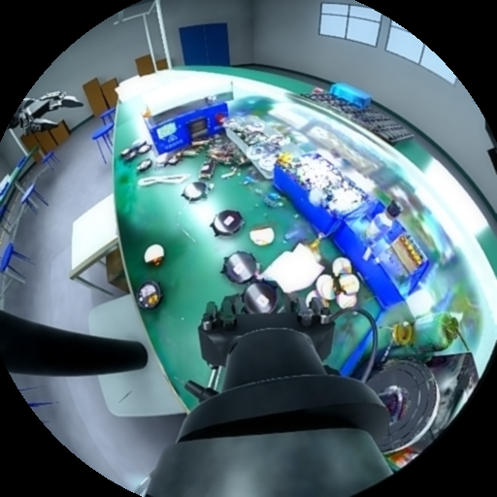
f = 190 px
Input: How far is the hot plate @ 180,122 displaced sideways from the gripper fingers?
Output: 18cm left
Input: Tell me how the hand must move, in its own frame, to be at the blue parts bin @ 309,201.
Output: 8cm right, 13cm up, 4cm forward
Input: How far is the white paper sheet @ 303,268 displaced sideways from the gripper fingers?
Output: 6cm right
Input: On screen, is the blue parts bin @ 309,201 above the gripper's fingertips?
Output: yes
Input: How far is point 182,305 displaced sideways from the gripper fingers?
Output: 11cm left
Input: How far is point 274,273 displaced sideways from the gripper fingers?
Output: 2cm right
